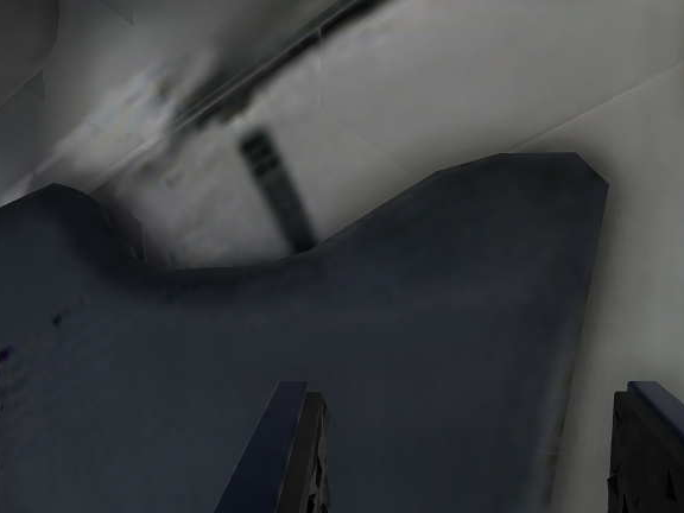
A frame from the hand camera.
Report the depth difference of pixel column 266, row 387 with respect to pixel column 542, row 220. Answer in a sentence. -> The depth gap between pixel column 542, row 220 and the farther pixel column 266, row 387 is 26 millimetres.
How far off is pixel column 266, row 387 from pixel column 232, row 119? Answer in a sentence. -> The distance separating pixel column 232, row 119 and pixel column 266, row 387 is roughly 50 millimetres.
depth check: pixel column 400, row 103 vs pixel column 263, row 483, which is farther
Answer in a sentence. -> Of pixel column 400, row 103 and pixel column 263, row 483, the camera is farther from pixel column 400, row 103.
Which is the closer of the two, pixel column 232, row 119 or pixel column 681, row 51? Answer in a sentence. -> Of pixel column 232, row 119 and pixel column 681, row 51, the shallower in depth is pixel column 681, row 51.
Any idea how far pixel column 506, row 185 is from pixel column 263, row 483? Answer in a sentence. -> A straight line from pixel column 506, row 185 to pixel column 263, row 483 would be 57 millimetres long.
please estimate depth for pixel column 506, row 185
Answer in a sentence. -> The distance from the camera to pixel column 506, row 185 is 107 millimetres.
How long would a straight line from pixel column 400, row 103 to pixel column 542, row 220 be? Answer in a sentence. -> Between pixel column 400, row 103 and pixel column 542, row 220, the distance is 34 millimetres.
